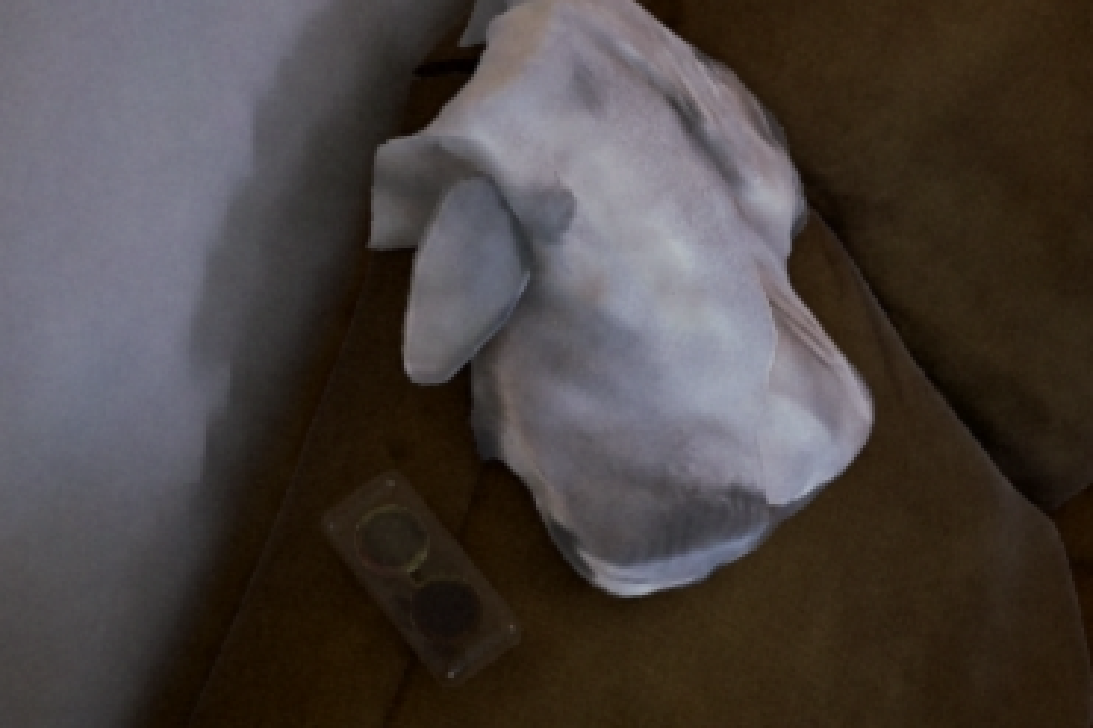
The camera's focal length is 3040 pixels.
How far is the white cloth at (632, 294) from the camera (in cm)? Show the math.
True span ≈ 26.4 cm
Edges: (459, 94), (811, 500)
Span in pixels = √((811 − 459)² + (500 − 94)²) = 537 px
Depth = focal length × true span / span in pixels = 3040 × 26.4 / 537 = 149.5 cm
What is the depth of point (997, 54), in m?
1.676
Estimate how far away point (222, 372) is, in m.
1.573
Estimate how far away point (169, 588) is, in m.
1.572
